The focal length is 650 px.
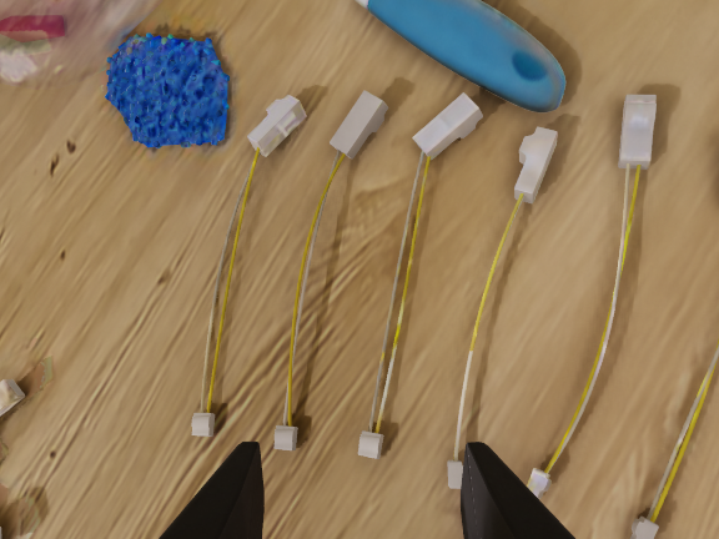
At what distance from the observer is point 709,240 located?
223 millimetres

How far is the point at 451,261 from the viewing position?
244 millimetres

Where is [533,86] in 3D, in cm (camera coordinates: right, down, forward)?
(6.5, -6.9, 24.6)

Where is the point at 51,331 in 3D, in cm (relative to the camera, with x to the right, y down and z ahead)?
(-13.7, 2.7, 28.2)

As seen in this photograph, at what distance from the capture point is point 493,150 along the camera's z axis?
9.95 inches

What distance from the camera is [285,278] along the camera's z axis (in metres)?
0.260

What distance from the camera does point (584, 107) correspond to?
0.248m

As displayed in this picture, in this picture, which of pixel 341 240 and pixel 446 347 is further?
pixel 341 240

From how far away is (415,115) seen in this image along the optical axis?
0.266 m

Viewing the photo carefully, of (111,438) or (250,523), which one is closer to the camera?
(250,523)

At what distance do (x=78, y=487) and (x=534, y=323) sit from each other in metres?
0.190

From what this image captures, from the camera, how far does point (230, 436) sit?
0.247m

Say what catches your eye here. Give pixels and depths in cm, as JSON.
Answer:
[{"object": "blue-handled utensil", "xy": [521, 77], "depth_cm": 24.8}]

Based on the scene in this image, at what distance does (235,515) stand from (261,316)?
0.580 ft

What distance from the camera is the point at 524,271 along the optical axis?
0.236m

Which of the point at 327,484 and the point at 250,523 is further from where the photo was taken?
the point at 327,484

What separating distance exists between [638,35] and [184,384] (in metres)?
0.223

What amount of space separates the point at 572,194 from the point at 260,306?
127mm
